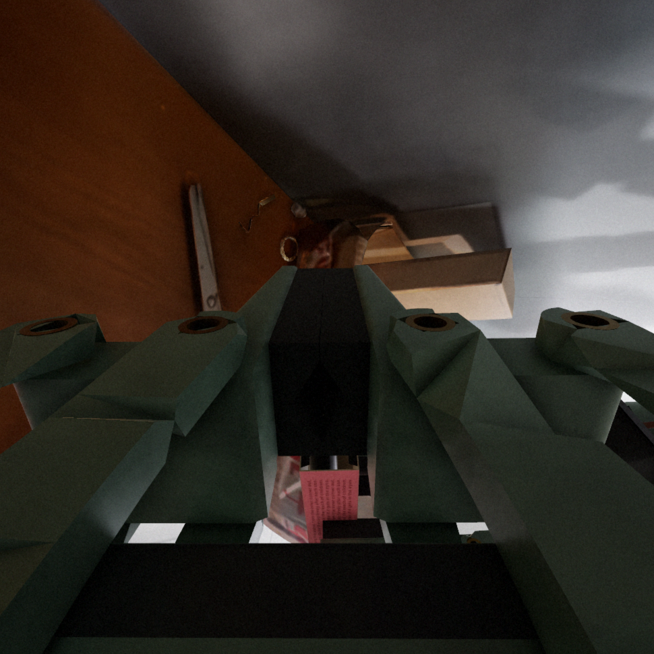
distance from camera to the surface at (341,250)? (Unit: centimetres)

The surface at (341,250) sits about 31 cm away.

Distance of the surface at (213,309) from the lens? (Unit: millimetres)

The surface at (213,309) sits about 275 mm away.

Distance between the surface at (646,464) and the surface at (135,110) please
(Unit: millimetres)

Around 304 mm, point to point.

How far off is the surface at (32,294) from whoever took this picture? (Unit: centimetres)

19 cm or so.

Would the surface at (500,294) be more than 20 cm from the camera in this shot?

yes

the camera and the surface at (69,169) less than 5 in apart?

no

